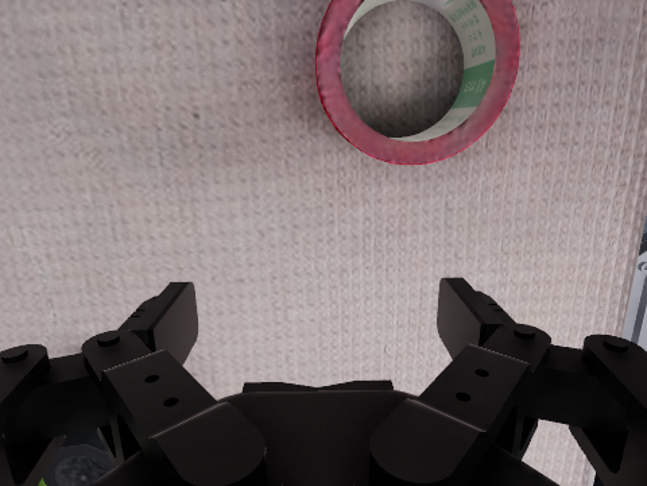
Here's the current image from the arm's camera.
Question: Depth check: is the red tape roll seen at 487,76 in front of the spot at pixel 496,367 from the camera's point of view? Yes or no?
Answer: No.

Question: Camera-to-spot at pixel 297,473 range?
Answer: 0.064 meters.

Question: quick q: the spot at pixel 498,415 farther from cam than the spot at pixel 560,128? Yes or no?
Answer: No.

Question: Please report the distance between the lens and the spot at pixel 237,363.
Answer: 0.302 meters.

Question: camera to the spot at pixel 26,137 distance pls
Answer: 0.255 meters.

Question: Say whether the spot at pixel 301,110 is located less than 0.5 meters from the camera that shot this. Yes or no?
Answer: Yes.

